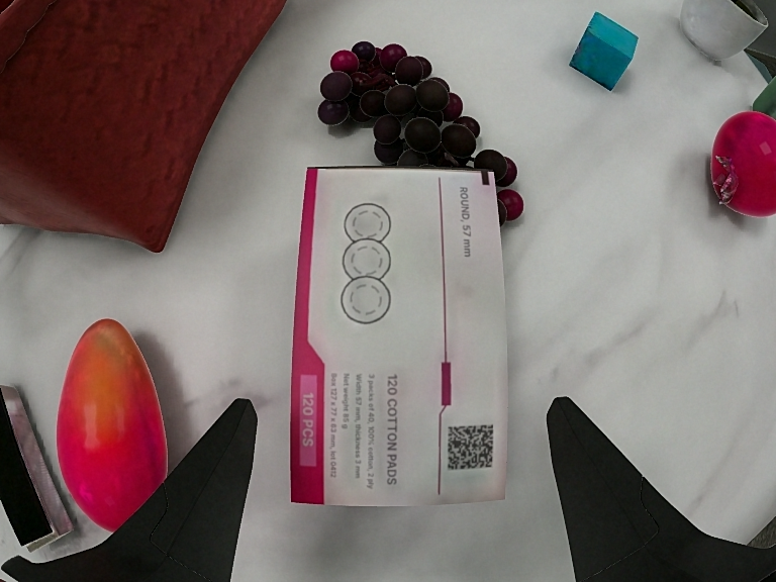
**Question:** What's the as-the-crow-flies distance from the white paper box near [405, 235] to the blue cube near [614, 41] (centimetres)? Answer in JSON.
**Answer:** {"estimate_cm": 23.9}

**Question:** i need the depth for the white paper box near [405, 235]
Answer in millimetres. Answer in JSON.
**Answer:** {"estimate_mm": 140}

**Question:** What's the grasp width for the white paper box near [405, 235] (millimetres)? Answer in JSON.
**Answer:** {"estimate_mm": 76}

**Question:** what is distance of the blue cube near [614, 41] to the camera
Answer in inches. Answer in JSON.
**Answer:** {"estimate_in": 8.1}

